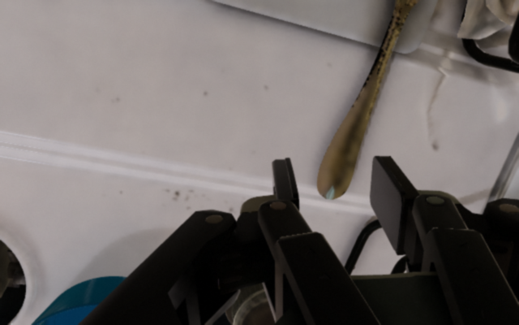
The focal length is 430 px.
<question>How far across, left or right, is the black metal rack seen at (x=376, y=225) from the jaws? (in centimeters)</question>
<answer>5.9 centimeters to the right.</answer>
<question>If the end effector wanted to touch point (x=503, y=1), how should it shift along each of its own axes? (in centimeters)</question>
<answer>12.1 centimeters to the right, 6.2 centimeters up, 11.7 centimeters forward.</answer>
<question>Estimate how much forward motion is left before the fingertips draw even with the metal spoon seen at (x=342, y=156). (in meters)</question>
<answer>0.091 meters.</answer>
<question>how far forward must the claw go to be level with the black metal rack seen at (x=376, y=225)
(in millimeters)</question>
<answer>113 millimeters.</answer>
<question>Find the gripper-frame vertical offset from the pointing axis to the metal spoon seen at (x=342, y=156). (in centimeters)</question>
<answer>2.8 centimeters down.</answer>
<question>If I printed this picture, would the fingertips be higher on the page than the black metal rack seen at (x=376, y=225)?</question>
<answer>Yep.</answer>
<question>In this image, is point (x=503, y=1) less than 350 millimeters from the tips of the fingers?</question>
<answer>Yep.</answer>
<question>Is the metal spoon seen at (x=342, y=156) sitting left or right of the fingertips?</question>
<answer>Right.</answer>
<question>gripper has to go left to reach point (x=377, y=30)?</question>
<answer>Nope.</answer>
